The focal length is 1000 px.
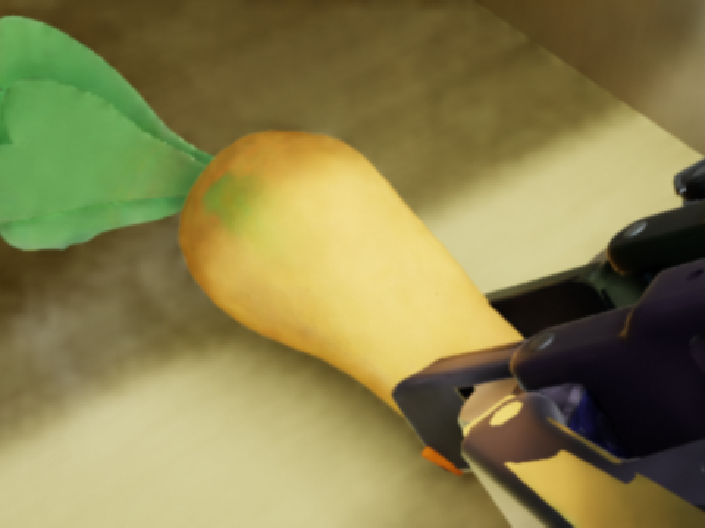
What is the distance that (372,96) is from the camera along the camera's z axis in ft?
1.026

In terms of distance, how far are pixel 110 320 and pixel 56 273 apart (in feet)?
0.081

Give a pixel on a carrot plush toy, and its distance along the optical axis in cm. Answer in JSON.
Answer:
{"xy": [262, 213], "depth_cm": 19.2}

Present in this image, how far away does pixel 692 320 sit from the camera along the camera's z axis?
129 mm

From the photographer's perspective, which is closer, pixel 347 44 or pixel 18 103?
pixel 18 103

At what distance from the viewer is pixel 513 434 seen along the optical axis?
13.2cm

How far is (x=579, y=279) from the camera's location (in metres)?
0.178

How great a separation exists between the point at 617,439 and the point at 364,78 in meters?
0.193

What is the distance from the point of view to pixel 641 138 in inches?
11.54

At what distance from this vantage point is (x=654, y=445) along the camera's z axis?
0.145 meters

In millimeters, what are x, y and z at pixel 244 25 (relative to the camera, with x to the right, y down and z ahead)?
(-37, -82, 342)

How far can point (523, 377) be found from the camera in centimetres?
15.3

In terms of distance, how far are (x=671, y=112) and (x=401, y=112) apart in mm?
79

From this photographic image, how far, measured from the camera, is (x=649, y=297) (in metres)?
0.135

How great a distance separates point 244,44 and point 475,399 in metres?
0.202

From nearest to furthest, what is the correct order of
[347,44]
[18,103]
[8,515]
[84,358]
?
[18,103] → [8,515] → [84,358] → [347,44]

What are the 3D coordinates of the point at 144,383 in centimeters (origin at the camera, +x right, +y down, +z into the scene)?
(-5.1, 2.9, 24.4)

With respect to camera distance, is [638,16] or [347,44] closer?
[638,16]
